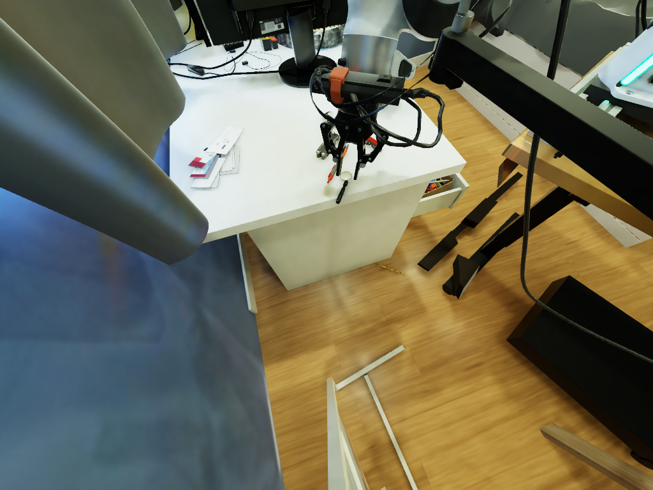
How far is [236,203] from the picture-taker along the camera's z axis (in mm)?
549

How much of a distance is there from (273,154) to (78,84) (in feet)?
1.216

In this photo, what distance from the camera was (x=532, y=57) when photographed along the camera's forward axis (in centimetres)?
134.4

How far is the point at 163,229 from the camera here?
27.8 cm

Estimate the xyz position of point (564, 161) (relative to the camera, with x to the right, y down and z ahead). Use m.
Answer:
(0.533, -0.188, 0.507)

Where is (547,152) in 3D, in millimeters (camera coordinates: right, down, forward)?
(509, -214, 522)

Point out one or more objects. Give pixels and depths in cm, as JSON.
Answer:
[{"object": "open drawer", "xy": [447, 201], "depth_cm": 93.5}, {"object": "flat white rectangle", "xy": [217, 147], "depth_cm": 62.9}, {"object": "paper packet", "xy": [201, 184], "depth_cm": 57.2}]

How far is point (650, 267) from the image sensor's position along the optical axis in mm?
1163

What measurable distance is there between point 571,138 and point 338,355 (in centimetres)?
106.5

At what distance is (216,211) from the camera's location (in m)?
0.540

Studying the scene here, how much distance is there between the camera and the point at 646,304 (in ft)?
3.552

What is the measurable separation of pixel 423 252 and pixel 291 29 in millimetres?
1102

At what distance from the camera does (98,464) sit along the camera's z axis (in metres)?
0.283

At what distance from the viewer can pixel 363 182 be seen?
563mm

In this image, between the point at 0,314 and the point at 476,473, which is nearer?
the point at 0,314

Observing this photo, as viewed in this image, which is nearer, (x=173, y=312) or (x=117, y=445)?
(x=117, y=445)

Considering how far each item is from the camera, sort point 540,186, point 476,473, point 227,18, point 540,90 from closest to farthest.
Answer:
1. point 540,90
2. point 227,18
3. point 476,473
4. point 540,186

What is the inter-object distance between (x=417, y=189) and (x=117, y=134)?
2.369 feet
